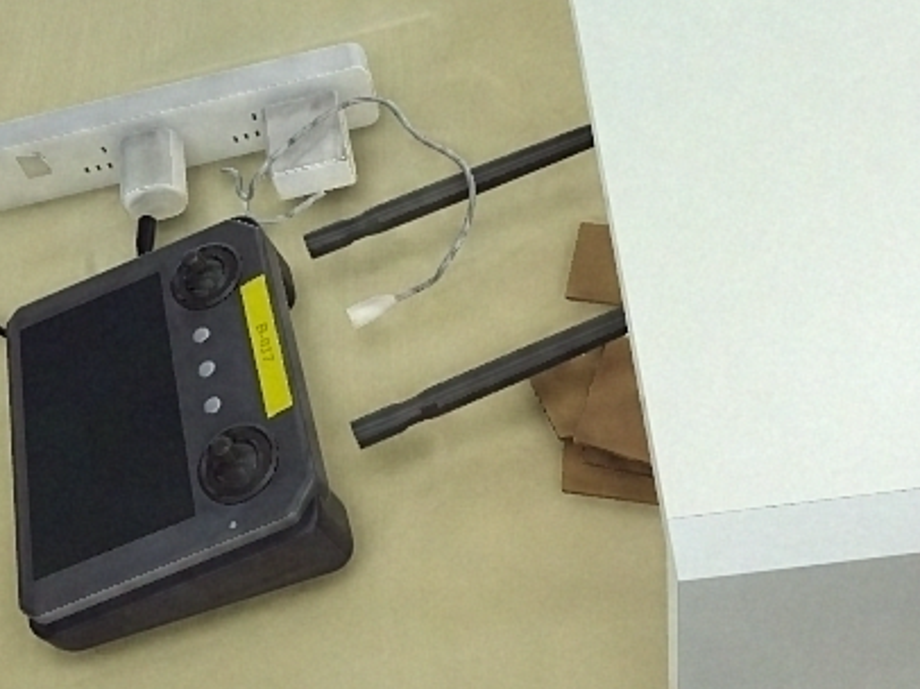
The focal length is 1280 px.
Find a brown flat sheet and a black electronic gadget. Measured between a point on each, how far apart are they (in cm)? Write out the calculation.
Brown flat sheet: at (576, 474), depth: about 58.5 cm
Black electronic gadget: at (168, 368), depth: about 59.7 cm
Difference across the image: about 19.5 cm
Depth difference = 59.7 - 58.5 = 1.2 cm
Straight-line distance = sqrt(difference across the image^2 + depth difference^2) = sqrt(19.5^2 + 1.2^2) = 19.5 cm
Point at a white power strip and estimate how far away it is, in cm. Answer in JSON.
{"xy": [166, 139], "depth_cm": 71.0}
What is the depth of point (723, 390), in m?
0.321
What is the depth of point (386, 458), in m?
0.608
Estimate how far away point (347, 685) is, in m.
0.543
